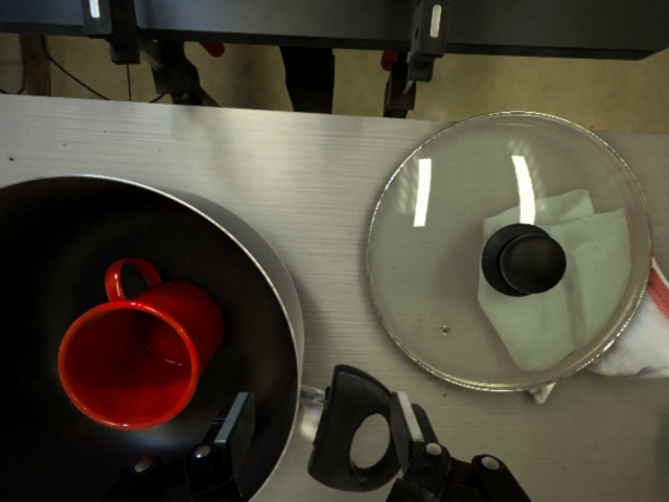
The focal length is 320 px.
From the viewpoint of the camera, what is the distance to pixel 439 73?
1.15 m

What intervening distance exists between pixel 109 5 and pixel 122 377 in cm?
25.2

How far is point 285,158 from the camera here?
0.28 metres

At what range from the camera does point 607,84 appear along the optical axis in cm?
117.9

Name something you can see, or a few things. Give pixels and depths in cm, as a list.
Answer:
- red mug [109,362]: 24.8 cm
- glass lid [544,278]: 23.2 cm

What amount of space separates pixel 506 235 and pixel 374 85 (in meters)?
1.06

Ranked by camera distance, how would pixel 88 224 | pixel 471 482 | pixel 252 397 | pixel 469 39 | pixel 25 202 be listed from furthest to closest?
pixel 88 224, pixel 469 39, pixel 25 202, pixel 252 397, pixel 471 482

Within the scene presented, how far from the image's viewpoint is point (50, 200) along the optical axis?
0.22 meters

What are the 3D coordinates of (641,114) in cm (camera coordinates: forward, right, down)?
(119.9, 115.3, -51.3)

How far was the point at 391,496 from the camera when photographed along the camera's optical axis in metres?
0.10

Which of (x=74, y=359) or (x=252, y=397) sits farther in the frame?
(x=74, y=359)

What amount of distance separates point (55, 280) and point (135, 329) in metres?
0.08

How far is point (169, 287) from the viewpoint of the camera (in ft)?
0.87

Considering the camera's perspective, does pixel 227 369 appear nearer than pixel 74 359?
No

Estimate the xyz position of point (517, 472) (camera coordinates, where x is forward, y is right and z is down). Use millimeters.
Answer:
(332, 191, 230)

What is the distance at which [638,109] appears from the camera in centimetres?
119.6

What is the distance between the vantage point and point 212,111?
272 millimetres

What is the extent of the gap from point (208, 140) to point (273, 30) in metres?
0.10
